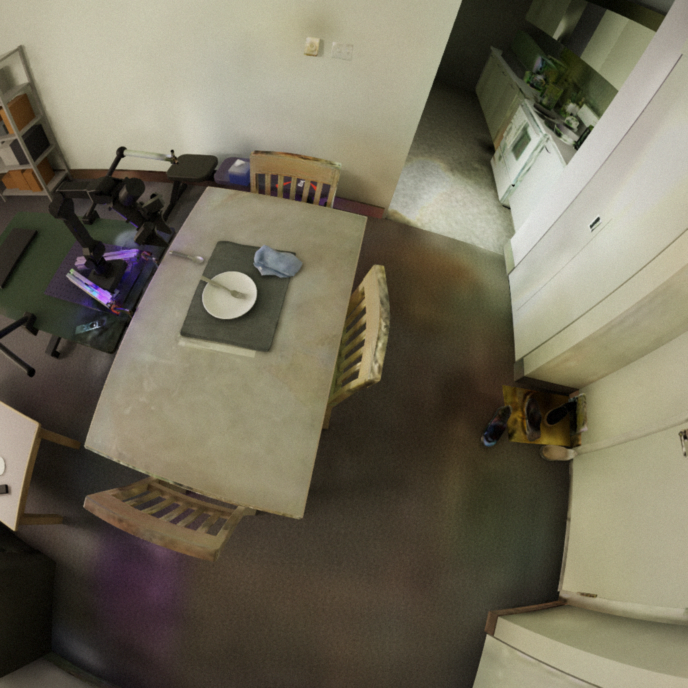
| line length the spot at pixel (x=244, y=346) to the dark rectangular slab at (x=12, y=242) | 148.6 cm |
| the dark rectangular slab at (x=12, y=242) camera distance | 111.7 cm |
| the wooden chair at (x=375, y=278) depth estimate | 114.4 cm |
| d(the spot at pixel (x=209, y=383), the shoe at (x=501, y=414)) | 165.0 cm |
| distance from the spot at pixel (x=451, y=470) to the blue cloth napkin at (x=265, y=265) | 145.5 cm |
